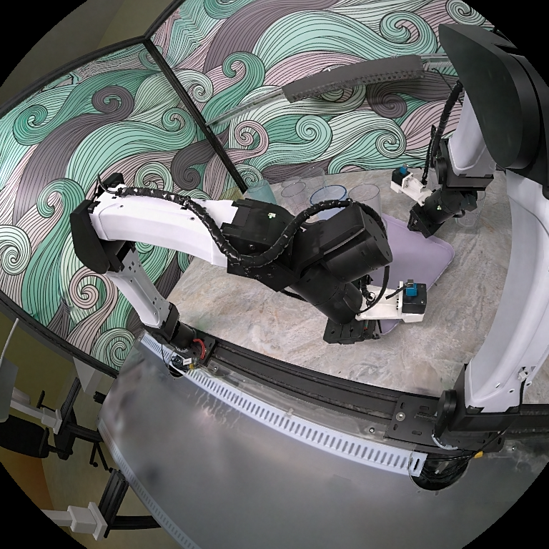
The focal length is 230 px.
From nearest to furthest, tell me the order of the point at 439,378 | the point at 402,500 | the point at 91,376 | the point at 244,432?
the point at 402,500 < the point at 439,378 < the point at 244,432 < the point at 91,376

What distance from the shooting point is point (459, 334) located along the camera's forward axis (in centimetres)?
29.6

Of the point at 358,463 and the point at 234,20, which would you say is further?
the point at 234,20

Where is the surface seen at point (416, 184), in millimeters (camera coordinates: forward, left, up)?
(368, -280, 177)

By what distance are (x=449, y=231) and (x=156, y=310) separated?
672 millimetres

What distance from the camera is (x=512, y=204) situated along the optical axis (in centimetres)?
8.0

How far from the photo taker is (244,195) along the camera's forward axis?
1.037 meters

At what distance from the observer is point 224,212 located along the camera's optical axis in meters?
0.225

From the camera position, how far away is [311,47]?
18.10 inches

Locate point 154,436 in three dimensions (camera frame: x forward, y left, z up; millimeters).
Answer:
(415, 299, -404)

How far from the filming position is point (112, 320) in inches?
25.51

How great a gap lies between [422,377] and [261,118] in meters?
0.964

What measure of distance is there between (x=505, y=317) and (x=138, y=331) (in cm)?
93.6

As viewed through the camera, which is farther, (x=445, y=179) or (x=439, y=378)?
(x=439, y=378)

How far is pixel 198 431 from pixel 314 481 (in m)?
0.265

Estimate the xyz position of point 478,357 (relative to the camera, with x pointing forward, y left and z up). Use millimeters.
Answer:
(140, -186, -76)

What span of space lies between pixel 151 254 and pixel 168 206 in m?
0.649

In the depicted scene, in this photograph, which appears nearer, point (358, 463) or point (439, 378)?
point (358, 463)

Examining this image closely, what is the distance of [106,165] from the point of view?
0.572 meters

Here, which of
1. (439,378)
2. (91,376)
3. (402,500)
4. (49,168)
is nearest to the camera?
(402,500)

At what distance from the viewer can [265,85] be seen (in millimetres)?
634

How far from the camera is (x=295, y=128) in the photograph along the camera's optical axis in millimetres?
755

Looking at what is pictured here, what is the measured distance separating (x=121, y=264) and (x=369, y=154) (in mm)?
837
